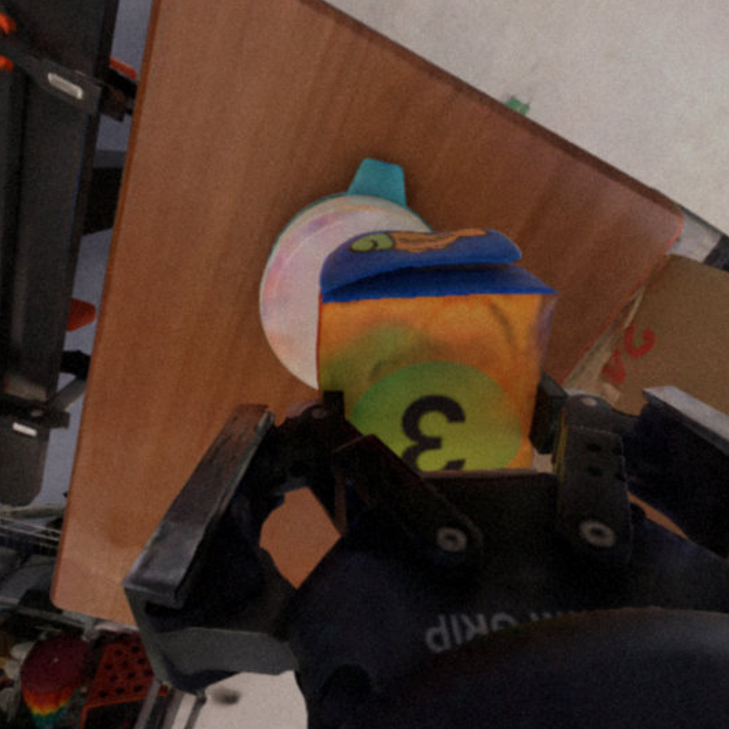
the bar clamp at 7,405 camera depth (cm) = 34
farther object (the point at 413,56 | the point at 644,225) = point at 644,225
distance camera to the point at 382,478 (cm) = 9
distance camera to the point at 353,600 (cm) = 7
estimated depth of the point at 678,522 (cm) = 11
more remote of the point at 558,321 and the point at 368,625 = point at 558,321
